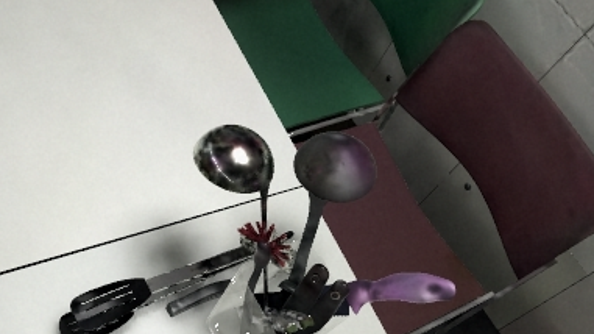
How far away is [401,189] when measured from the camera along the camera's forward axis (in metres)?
1.515

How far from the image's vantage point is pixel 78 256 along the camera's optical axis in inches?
33.01

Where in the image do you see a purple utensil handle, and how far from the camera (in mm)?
(381, 289), 705 mm

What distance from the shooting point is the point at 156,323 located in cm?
83.0

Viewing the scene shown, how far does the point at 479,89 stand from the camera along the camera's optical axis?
1.392m

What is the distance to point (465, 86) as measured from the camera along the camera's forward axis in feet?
4.634

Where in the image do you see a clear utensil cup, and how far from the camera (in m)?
(233, 311), 0.770 m

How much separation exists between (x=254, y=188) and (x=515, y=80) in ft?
2.672

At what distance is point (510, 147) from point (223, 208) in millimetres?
678

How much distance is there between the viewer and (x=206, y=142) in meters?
0.689

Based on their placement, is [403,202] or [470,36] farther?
[403,202]

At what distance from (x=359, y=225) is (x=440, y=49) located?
39.4cm

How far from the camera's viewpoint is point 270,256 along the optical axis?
71.4cm

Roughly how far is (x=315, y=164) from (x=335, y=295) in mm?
142

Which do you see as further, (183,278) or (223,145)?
(183,278)

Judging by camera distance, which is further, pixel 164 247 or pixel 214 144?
pixel 164 247

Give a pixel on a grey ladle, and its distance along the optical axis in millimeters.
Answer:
(340, 161), 735 millimeters

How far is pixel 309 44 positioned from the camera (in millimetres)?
1662

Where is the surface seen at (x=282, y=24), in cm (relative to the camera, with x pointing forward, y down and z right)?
(165.6, -34.3, -3.6)

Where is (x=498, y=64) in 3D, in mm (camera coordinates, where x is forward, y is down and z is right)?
(1355, -195, 384)

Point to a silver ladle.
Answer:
(217, 161)
